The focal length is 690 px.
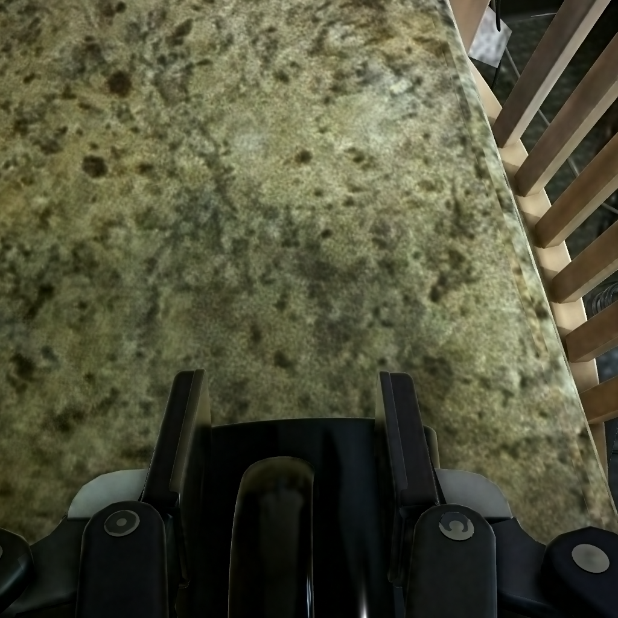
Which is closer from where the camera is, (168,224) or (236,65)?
(168,224)

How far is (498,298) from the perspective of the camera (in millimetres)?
272

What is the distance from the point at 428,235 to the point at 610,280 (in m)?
1.15

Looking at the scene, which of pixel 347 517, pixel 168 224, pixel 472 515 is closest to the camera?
pixel 472 515

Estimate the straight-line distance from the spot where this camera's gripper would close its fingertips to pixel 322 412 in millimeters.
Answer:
111

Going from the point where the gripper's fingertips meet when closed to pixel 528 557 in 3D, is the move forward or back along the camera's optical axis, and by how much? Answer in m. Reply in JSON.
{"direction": "back", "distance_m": 0.045}

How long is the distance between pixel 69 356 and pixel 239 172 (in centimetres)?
10.1

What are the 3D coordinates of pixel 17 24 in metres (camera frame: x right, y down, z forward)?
(-0.132, -0.129, 0.314)

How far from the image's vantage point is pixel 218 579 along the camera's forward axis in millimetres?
166

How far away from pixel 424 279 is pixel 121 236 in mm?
123

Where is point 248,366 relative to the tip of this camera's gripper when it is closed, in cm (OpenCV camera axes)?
(-2.1, 0.1, 11.5)

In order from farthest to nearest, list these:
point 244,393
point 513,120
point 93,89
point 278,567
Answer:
point 513,120 > point 93,89 > point 244,393 > point 278,567

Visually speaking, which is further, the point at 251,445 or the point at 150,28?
the point at 150,28

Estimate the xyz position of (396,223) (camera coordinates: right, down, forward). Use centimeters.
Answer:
(3.6, -3.5, 28.2)

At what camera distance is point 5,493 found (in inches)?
9.81

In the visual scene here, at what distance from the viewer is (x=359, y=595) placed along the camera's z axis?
0.16 metres

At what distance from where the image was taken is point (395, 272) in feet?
0.90

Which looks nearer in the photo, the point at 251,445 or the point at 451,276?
the point at 251,445

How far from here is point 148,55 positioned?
30.8 centimetres

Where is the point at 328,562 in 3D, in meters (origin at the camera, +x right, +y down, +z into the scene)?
(0.005, 0.060, 0.163)

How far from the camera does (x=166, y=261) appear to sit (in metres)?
0.28

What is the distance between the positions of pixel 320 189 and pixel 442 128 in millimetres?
60

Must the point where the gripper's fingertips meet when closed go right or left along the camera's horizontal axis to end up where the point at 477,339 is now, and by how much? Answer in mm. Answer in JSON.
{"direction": "right", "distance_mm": 67}

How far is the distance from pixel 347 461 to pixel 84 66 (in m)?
0.23

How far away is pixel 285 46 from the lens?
310 mm

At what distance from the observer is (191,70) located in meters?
0.31

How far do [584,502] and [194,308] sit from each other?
161mm
